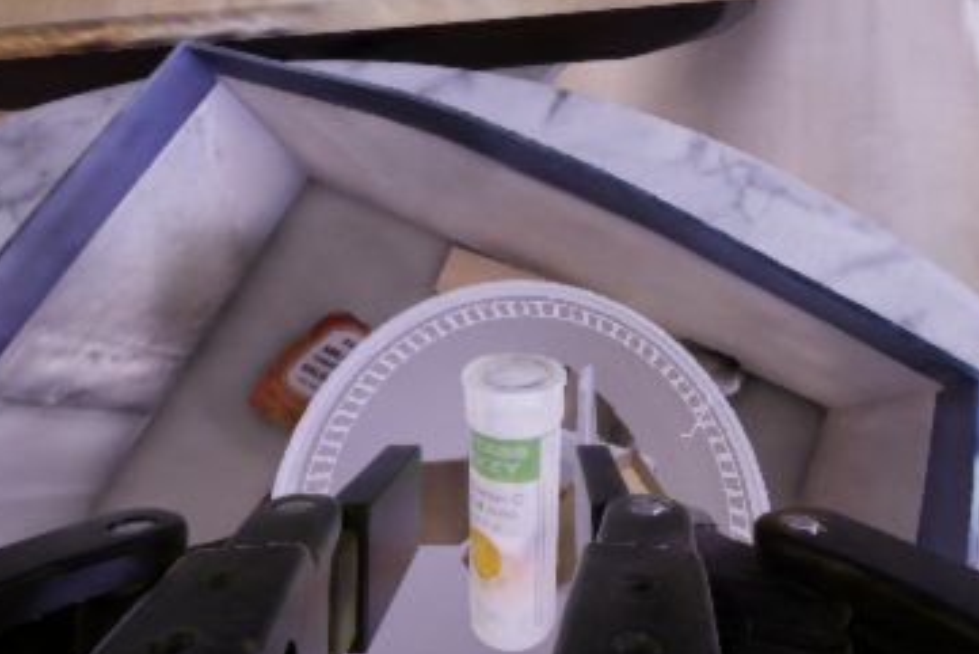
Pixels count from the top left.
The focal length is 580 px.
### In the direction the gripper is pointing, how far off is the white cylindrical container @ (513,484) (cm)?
Something like 5.2 cm.

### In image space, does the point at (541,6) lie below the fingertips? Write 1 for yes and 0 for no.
0.

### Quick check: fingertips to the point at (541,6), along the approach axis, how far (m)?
It's 0.194 m.

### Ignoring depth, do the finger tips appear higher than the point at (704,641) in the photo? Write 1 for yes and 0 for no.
1.

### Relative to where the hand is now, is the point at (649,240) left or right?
Going by the photo, right.

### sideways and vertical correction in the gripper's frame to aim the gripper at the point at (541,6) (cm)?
To center the point at (541,6) on the tool axis, the gripper moves 0.8 cm to the right and 20.5 cm up.

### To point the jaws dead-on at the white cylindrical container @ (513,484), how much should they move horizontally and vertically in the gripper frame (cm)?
To center the white cylindrical container @ (513,484) on the tool axis, the gripper moves 0.1 cm to the right and 1.5 cm down.

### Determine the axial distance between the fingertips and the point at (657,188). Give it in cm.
Roughly 19.3 cm ahead of the tips.

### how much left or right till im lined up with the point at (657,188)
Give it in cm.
7.2 cm to the right to line up with the point at (657,188).

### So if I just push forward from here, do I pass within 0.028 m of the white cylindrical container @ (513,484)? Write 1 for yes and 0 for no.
1

